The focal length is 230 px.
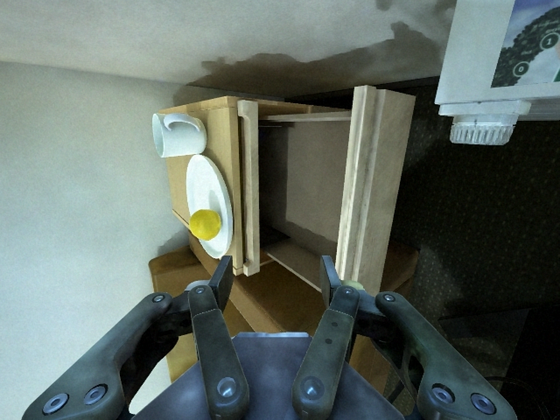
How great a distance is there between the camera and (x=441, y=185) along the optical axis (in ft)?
2.693

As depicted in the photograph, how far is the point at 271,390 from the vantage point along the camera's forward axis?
7.3 cm

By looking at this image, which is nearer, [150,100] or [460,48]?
[460,48]

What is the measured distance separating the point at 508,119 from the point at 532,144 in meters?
0.586

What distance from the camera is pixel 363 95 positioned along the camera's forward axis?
0.289 m

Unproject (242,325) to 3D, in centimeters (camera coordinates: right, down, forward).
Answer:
(-18.3, 57.2, 114.4)

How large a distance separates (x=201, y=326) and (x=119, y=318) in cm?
118.7

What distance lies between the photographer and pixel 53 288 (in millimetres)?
823

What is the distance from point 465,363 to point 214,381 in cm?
8.3

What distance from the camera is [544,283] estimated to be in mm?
667

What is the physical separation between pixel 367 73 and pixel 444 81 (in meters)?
0.460

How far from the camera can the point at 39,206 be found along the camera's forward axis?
2.444 feet

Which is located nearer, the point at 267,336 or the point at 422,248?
the point at 267,336

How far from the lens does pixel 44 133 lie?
0.708 metres

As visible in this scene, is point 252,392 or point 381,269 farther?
point 381,269

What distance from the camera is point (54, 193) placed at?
0.758m

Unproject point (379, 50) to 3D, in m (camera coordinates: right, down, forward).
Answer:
(0.204, -0.328, 0.477)
